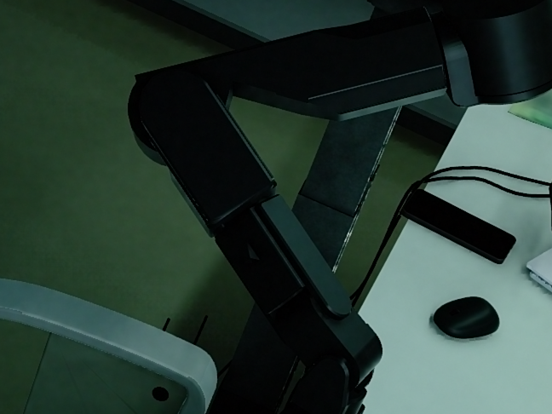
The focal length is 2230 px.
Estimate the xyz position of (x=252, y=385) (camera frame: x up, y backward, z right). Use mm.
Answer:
(-232, -2904, -30)

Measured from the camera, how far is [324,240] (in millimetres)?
2764

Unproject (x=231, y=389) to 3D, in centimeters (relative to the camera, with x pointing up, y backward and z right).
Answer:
(-23.9, -291.6, -5.8)

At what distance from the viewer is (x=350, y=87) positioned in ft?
7.749

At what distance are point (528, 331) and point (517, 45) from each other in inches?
28.00

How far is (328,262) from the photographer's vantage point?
9.115ft

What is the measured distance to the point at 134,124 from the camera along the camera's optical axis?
7.721ft

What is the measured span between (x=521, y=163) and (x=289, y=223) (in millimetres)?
1027

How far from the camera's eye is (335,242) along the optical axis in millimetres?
2761

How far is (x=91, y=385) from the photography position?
286.0cm

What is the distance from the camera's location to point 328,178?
2721 mm

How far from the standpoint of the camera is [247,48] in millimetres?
2370

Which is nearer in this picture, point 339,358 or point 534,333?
point 339,358

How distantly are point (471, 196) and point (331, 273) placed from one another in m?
0.876

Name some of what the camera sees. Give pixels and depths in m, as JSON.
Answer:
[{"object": "black phone", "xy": [434, 208], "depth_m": 3.130}, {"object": "black computer mouse", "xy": [461, 320], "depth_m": 2.904}]

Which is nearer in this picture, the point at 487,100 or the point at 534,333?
the point at 487,100

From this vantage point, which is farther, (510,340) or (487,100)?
(510,340)

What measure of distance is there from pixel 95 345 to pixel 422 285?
0.463 metres
